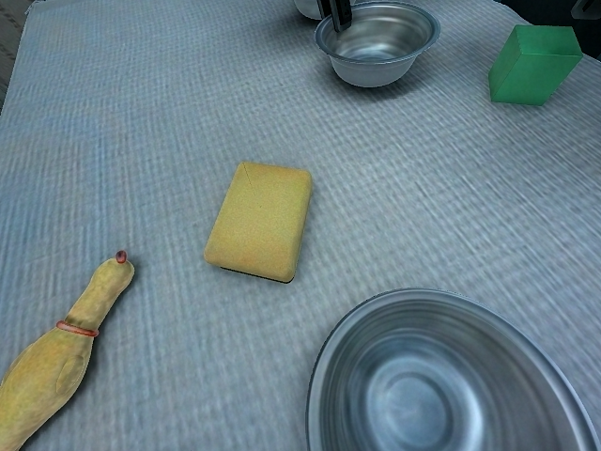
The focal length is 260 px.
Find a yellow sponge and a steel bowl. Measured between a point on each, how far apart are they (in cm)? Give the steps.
Yellow sponge: at (249, 237), depth: about 19.8 cm
Steel bowl: at (374, 23), depth: about 32.3 cm
Gap across the image: about 29.0 cm
Depth gap = 32.3 - 19.8 = 12.5 cm
Straight-line distance = sqrt(gap across the image^2 + depth gap^2) = sqrt(29.0^2 + 12.5^2) = 31.6 cm
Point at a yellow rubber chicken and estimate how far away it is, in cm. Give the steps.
Position in the image: (41, 364)
Edges: (44, 334), (85, 371)
Apparent size = sqrt((85 - 44)^2 + (371 - 334)^2) = 55 px
Physical size: about 3.7 cm
Distance = focal length * physical size / apparent size = 260 * 3.7 / 55 = 17.5 cm
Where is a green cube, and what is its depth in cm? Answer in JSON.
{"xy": [537, 75], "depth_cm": 25.4}
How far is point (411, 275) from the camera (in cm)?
20.4
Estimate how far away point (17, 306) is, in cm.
21.8
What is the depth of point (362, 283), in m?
0.204
